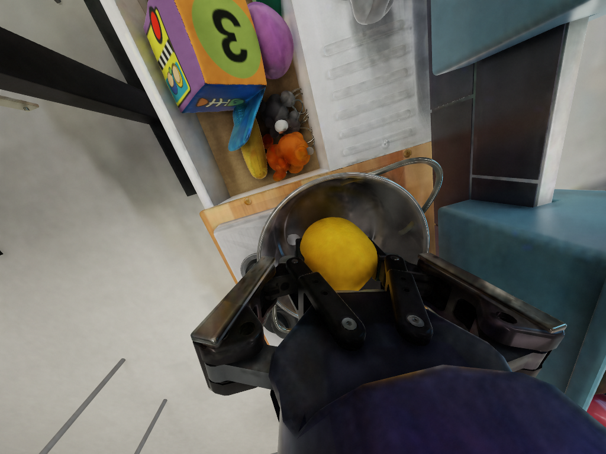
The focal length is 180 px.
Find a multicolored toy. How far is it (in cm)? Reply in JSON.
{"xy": [210, 39], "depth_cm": 16.0}
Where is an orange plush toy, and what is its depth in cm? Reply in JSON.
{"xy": [295, 156], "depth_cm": 24.0}
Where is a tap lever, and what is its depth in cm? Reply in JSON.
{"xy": [377, 9], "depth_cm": 12.1}
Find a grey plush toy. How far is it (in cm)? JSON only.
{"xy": [276, 110], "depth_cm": 24.1}
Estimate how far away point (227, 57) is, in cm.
17.0
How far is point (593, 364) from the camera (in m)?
0.082
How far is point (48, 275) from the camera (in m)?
0.866
